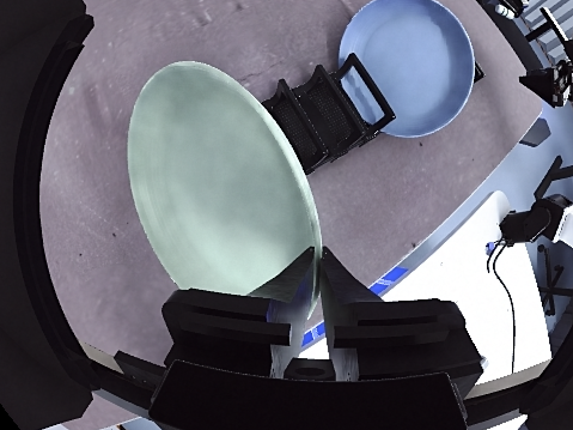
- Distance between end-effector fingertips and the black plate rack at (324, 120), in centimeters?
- 25.6 cm.
